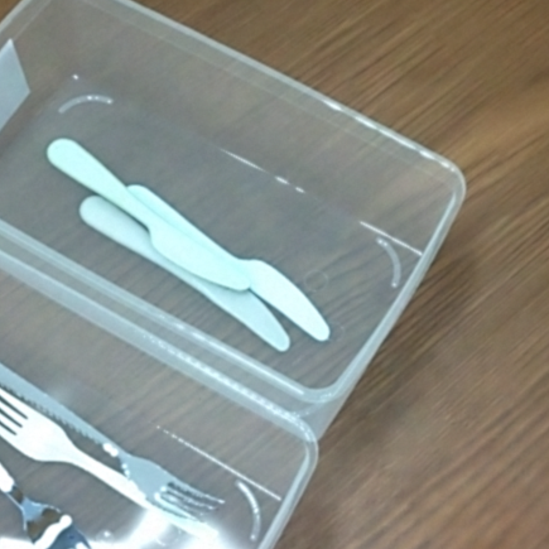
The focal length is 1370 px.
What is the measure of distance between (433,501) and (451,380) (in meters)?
0.082

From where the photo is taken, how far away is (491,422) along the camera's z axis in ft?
2.828

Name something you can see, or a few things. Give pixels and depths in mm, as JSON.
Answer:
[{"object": "pale green knife", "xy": [116, 193], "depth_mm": 909}, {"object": "white fork", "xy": [33, 432], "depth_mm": 845}, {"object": "silver fork", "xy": [56, 538], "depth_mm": 799}]

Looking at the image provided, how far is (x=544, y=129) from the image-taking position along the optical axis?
0.965 m

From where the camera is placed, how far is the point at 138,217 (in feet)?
2.965

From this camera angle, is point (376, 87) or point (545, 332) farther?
point (376, 87)

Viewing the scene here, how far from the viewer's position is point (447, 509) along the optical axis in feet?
2.740

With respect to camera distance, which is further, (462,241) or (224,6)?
(224,6)

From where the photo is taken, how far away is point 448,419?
86.2 cm

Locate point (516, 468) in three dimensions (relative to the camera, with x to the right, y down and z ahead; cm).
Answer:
(14.9, 12.0, 84.8)

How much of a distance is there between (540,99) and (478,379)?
0.741 feet

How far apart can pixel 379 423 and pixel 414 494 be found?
1.96 inches

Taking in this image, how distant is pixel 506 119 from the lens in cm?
96.9

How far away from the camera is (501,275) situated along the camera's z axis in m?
0.910

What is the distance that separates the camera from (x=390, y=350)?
0.883 meters

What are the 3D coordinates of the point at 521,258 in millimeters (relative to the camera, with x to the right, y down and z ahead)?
(165, -11, 917)

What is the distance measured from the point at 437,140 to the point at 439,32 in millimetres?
95

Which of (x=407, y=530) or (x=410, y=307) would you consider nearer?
(x=407, y=530)
